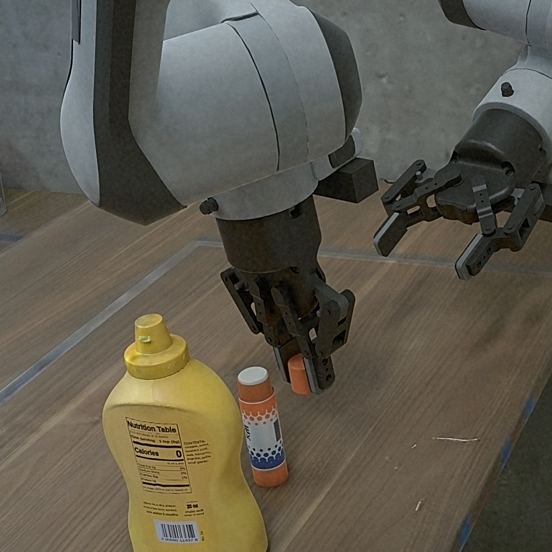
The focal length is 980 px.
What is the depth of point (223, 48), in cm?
55.8
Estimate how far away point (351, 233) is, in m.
1.19
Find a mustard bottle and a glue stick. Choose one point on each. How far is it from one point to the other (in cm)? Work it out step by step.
Mustard bottle: pixel (167, 445), depth ≈ 62.7 cm
Glue stick: pixel (262, 465), depth ≈ 75.4 cm
Offset across the image ≈ 6.2 cm
Depth offset = 75.4 - 62.7 = 12.7 cm
Straight-line distance = √(offset across the image² + depth offset²) = √(6.2² + 12.7²) = 14.1 cm
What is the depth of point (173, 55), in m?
0.55
